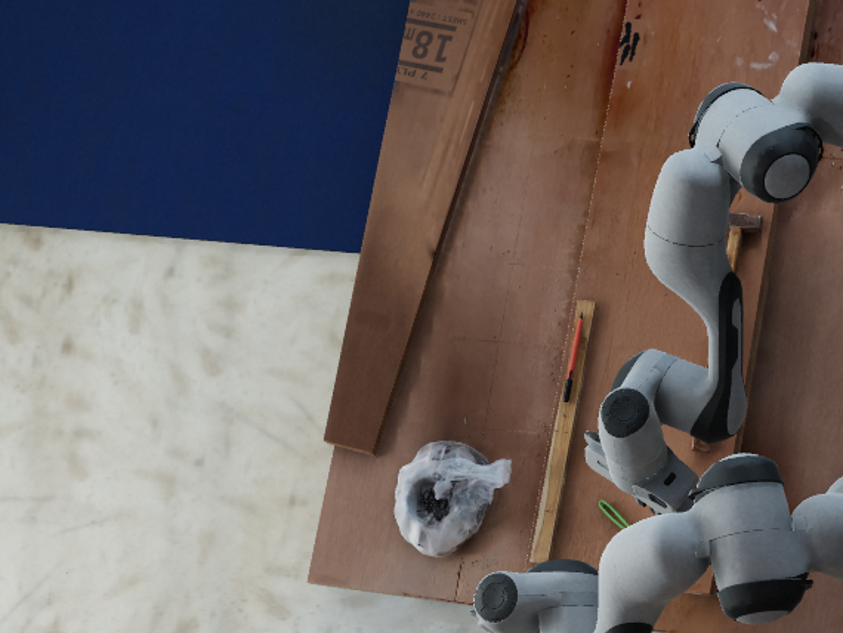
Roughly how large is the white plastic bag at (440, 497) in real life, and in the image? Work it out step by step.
Real span ~ 18.1 cm
Edges: (410, 544), (473, 448)
Apparent span = sqrt((473 - 410)**2 + (544 - 448)**2) = 115 px
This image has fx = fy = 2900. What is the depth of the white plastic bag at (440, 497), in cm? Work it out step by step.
Distance from the camera = focal length * real span / apparent span = 2900 * 18.1 / 115 = 456.4 cm
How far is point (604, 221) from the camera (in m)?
4.590
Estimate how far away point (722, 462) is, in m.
3.719
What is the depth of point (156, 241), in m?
5.034
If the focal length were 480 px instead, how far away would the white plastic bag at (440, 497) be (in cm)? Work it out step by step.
Distance from the camera = focal length * real span / apparent span = 480 * 18.1 / 115 = 75.5 cm
